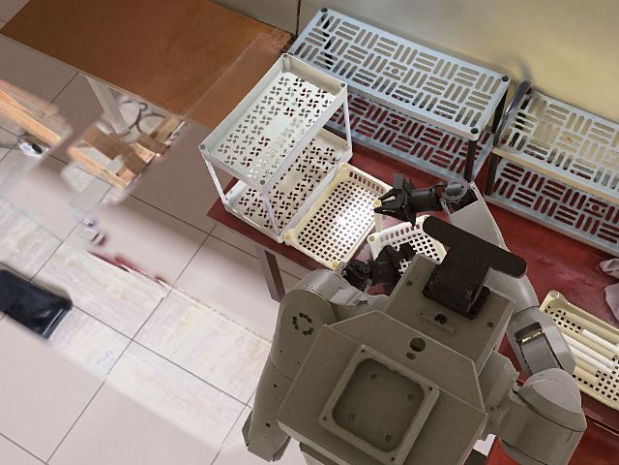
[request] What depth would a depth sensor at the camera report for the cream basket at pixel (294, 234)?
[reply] 6.9 ft
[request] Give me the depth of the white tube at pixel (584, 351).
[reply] 6.1 ft
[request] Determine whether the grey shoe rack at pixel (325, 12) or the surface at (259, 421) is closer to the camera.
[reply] The surface at (259, 421)
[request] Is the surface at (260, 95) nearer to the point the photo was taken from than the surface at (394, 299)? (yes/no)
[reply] No
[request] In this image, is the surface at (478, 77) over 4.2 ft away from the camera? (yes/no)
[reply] Yes
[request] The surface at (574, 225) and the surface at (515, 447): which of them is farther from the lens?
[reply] The surface at (574, 225)
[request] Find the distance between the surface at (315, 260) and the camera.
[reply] 6.7 ft
